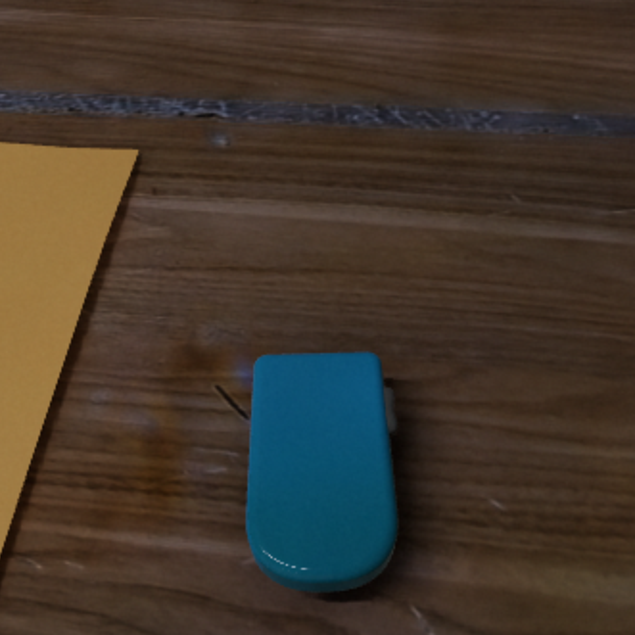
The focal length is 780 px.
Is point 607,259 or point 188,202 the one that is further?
point 188,202

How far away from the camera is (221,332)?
35.6cm

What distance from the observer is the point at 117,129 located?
1.452ft

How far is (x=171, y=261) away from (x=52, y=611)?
0.166 m

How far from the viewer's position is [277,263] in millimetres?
380

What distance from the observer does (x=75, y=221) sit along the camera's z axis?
39.5cm

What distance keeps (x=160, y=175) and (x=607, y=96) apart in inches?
10.45

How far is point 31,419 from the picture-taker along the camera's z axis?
1.067 ft

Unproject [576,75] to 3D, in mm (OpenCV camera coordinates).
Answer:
(158, -148, 466)

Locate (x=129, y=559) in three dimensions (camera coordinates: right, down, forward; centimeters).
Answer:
(-7.0, 9.0, 29.5)

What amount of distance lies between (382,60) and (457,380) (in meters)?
0.236

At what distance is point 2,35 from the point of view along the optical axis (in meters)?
0.502

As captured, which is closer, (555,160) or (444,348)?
(444,348)

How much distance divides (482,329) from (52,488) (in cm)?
19.6

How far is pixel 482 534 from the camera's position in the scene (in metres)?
0.299

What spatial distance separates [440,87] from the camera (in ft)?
1.515

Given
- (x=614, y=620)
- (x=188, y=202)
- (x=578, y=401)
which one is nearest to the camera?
(x=614, y=620)
